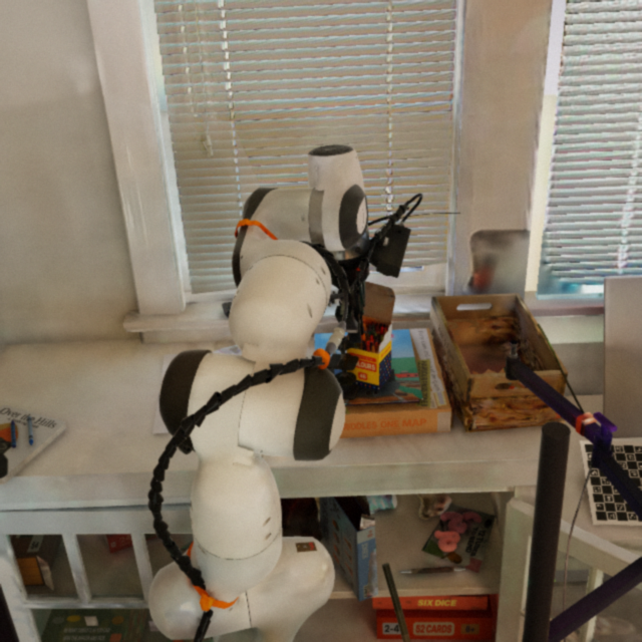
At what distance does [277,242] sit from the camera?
3.660 feet

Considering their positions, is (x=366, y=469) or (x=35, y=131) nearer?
(x=366, y=469)

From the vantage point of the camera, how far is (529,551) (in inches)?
64.17

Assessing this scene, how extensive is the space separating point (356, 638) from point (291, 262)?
4.290 ft

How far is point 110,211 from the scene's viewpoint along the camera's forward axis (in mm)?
1818

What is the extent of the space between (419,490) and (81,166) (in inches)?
36.84

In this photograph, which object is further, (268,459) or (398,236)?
(268,459)

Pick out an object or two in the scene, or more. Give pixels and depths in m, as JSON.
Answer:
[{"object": "red game box", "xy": [479, 621], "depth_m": 2.001}, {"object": "picture book", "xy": [406, 369], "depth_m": 1.706}, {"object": "blue box", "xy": [344, 529], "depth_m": 1.753}]

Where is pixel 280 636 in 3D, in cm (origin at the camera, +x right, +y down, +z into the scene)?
(-5.6, 43.3, 118.8)

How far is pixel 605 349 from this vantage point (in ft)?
5.59

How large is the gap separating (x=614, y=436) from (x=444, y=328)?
1.463 feet

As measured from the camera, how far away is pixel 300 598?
1.16 m

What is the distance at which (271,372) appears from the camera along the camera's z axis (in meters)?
0.93

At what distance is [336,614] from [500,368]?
77.6cm

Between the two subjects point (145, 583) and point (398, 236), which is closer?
point (398, 236)

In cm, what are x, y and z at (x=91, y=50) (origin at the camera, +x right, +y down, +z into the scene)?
(-43.7, -51.5, 165.1)

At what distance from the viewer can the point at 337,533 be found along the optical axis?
1.80m

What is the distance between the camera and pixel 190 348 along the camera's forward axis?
1.93 metres
